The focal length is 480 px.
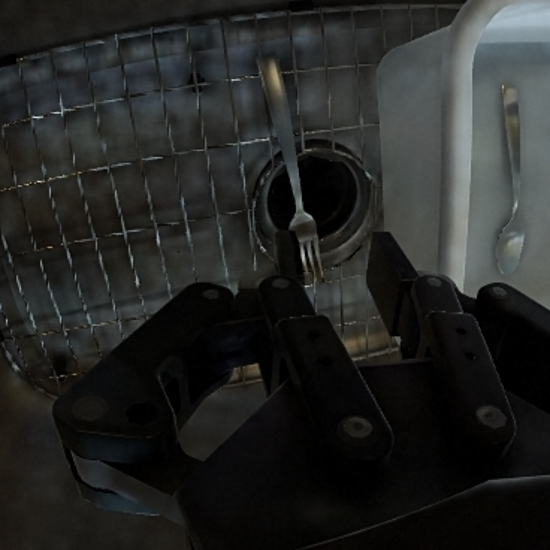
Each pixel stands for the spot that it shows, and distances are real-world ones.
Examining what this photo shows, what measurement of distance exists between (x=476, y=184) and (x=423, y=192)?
0.534 feet

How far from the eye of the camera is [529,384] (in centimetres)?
11.4

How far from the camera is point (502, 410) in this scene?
0.078m

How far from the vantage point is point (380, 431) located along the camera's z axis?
74 millimetres

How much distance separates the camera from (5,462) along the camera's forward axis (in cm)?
36.8

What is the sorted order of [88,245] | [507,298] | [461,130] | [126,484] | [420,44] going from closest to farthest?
[126,484], [507,298], [461,130], [420,44], [88,245]

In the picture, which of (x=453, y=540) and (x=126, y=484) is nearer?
(x=453, y=540)

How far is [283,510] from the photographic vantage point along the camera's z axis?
0.066 m

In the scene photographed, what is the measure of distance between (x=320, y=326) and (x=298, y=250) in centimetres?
5.2

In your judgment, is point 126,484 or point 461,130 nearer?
point 126,484

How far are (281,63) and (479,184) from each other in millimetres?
223

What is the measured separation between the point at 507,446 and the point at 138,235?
1.297 feet

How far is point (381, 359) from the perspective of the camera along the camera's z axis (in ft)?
1.701

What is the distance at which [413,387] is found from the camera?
0.093m

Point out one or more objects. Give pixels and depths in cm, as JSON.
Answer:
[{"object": "fork", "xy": [301, 221], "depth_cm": 40.6}, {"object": "spoon", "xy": [507, 238], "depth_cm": 46.6}]

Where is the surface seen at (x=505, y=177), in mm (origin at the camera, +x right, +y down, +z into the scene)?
(235, -95, 436)

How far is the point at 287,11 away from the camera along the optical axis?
332 mm

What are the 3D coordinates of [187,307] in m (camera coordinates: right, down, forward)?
(-0.021, 0.008, 0.113)
